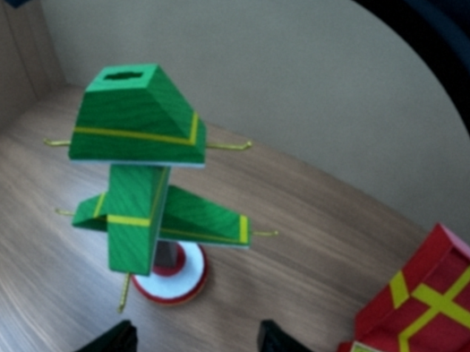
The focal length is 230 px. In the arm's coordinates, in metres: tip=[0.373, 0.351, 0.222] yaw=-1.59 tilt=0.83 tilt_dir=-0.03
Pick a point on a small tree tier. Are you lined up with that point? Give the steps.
Small tree tier: pixel (150, 126)
Going straight down, the gripper lands at: (194, 339)
Error right in the image ~ -0.025 m
Error up in the image ~ 0.088 m
Image right, in the arm's axes = (cos(yaw), sin(yaw)) = (cos(-1.59), sin(-1.59)) = (-0.019, -1.000)
Image up, in the arm's axes = (-sin(yaw), cos(yaw)) = (1.000, -0.019)
Move = error right * image right + error up * image up = -0.025 * (-0.019, -1.000) + 0.088 * (1.000, -0.019) = (0.088, 0.023) m
Goal = tip + move = (0.373, 0.351) + (0.088, 0.023) = (0.461, 0.374) m
Length of the move = sqrt(0.088**2 + 0.023**2) = 0.091 m
Lined up (within 0.02 m)? 0.091 >= 0.02, so no
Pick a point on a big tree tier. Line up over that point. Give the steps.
Big tree tier: pixel (188, 220)
Going straight down, the gripper lands at: (194, 339)
Error right in the image ~ -0.008 m
Error up in the image ~ 0.086 m
Image right, in the arm's axes = (cos(yaw), sin(yaw)) = (cos(-1.59), sin(-1.59)) = (-0.019, -1.000)
Image up, in the arm's axes = (-sin(yaw), cos(yaw)) = (1.000, -0.019)
Move = error right * image right + error up * image up = -0.008 * (-0.019, -1.000) + 0.086 * (1.000, -0.019) = (0.086, 0.006) m
Goal = tip + move = (0.373, 0.351) + (0.086, 0.006) = (0.459, 0.357) m
Length of the move = sqrt(0.086**2 + 0.006**2) = 0.086 m
Lined up already (within 0.02 m)? 0.086 >= 0.02, so no
